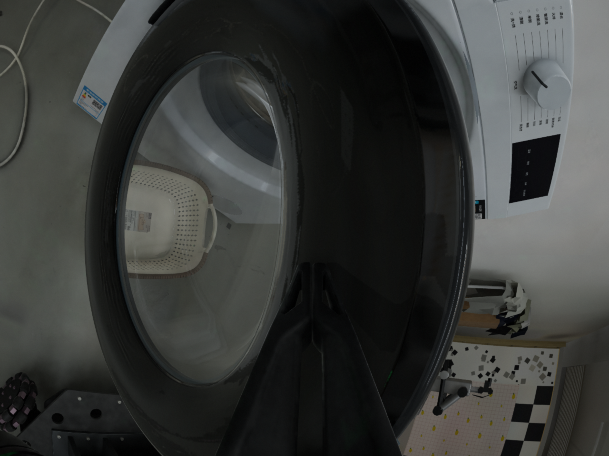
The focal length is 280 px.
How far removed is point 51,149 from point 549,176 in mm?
963

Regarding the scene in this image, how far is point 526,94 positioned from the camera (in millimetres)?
226

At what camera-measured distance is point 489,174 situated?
0.357m

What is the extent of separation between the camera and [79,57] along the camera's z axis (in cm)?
45.2

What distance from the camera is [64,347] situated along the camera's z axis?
0.451 meters

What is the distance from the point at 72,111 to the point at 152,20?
44.5cm

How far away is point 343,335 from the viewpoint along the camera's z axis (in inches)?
2.60

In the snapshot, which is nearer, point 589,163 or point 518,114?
point 518,114

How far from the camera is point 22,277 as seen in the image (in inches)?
15.17

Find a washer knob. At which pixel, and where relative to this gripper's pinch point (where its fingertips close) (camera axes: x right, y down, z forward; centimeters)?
(544, 74), offset (23.5, -16.6, 8.3)

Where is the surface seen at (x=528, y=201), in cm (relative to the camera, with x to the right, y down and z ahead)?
(39.2, -4.7, 38.5)

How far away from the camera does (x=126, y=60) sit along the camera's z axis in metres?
0.318

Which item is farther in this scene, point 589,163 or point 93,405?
point 589,163

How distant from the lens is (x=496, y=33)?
7.09 inches

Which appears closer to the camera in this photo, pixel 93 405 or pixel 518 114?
pixel 518 114

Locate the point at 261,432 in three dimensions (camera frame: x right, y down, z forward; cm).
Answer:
(-0.8, 4.0, 4.5)

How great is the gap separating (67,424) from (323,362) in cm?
63.4

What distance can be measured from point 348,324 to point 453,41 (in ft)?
0.927

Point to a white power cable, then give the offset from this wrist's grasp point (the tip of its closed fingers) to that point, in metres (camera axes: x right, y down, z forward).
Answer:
[25,83], offset (-0.617, -0.332, 0.248)
